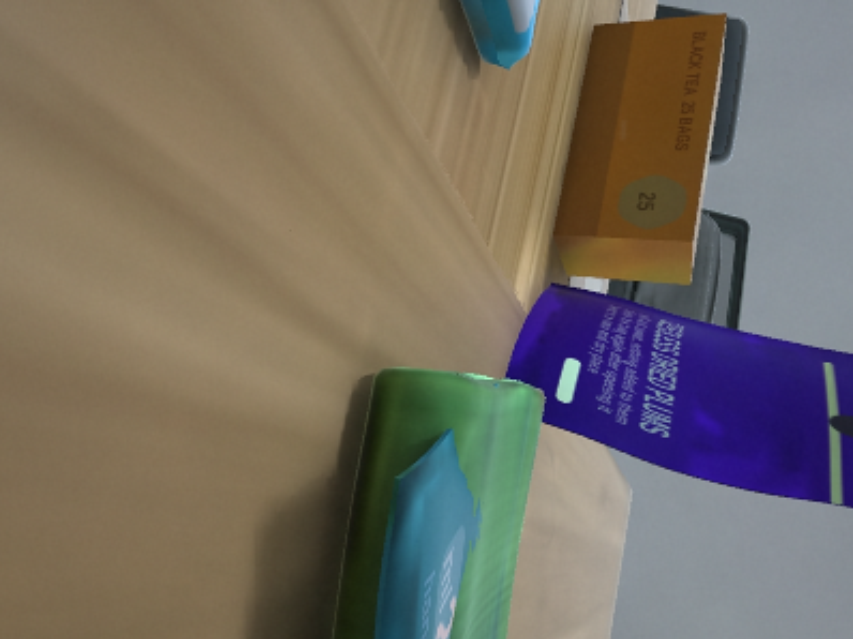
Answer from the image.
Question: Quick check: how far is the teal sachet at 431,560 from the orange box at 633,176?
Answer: Going straight from the teal sachet at 431,560 to the orange box at 633,176 covers 31.6 centimetres.

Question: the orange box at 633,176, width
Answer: Width-wise, the orange box at 633,176 comes in at 8.1 centimetres.

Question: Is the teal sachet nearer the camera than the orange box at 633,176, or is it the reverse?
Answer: Depth-wise, of the teal sachet and the orange box at 633,176, the nearer is the teal sachet.

